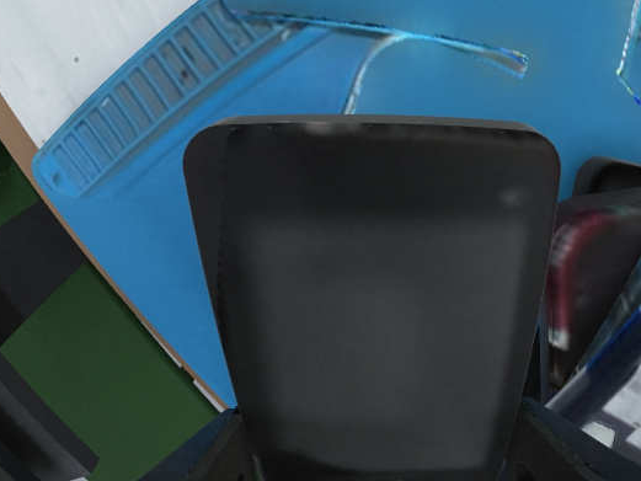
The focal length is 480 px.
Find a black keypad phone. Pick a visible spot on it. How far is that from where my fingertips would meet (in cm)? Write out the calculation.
Where the fingertips would meet: at (380, 429), depth ≈ 9.6 cm
Black keypad phone: at (404, 231), depth ≈ 6.9 cm
Forward = object depth - fingertip depth = 6.9 - 9.6 = -2.7 cm
Right of the fingertips ≈ 0.1 cm
Down from the fingertips ≈ -3.8 cm
Distance = √(forward² + right² + down²) = √((-2.7)² + 0.1² + (-3.8)²) = 4.7 cm
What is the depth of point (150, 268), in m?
0.170
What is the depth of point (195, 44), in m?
0.133
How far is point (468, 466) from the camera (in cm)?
9.2
